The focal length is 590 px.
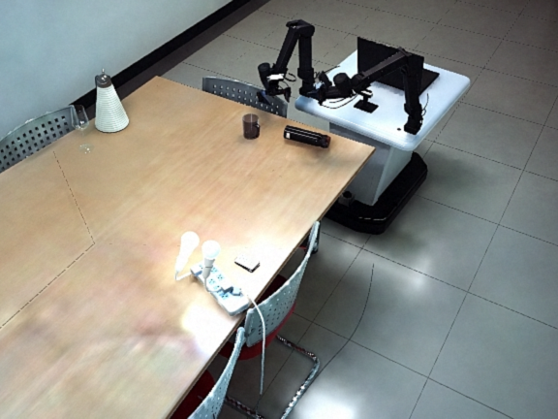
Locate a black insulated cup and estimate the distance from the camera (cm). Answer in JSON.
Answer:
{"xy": [307, 135], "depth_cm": 279.4}

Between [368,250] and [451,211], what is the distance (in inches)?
24.91

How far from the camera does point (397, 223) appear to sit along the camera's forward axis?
139.27 inches

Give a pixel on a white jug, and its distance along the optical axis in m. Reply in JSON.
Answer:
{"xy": [107, 94], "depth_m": 2.780}

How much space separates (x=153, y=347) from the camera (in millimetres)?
1968

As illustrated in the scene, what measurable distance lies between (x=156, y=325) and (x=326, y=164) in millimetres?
1121

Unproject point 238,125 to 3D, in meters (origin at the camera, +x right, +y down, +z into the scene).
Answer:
(-0.200, -0.416, 2.944)

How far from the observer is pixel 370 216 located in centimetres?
343.6

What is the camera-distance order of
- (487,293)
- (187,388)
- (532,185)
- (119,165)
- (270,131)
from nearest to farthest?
(187,388) → (119,165) → (270,131) → (487,293) → (532,185)

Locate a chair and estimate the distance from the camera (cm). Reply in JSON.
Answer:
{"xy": [272, 303], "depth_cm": 210.7}

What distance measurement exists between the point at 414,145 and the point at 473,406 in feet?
4.034

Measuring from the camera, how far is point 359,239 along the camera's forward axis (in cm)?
343.3

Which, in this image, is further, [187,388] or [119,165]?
[119,165]

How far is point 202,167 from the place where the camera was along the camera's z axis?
8.829ft

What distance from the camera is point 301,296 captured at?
3108 millimetres

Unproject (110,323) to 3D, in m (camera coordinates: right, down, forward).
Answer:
(-0.582, 0.394, 2.035)

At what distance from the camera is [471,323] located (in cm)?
301.2

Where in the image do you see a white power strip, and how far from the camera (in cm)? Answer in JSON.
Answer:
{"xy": [227, 297], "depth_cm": 209.2}

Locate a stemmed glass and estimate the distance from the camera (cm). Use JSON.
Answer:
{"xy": [77, 115], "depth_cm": 261.8}

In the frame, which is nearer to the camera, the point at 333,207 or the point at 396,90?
the point at 396,90

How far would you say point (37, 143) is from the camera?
9.424 feet

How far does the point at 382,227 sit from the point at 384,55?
951 millimetres
